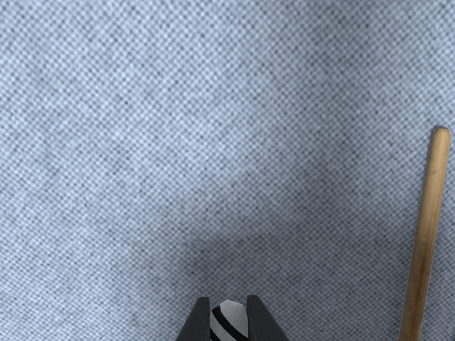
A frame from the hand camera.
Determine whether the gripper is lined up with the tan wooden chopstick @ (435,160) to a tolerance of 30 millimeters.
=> No
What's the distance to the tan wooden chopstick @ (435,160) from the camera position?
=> Roughly 103 millimeters
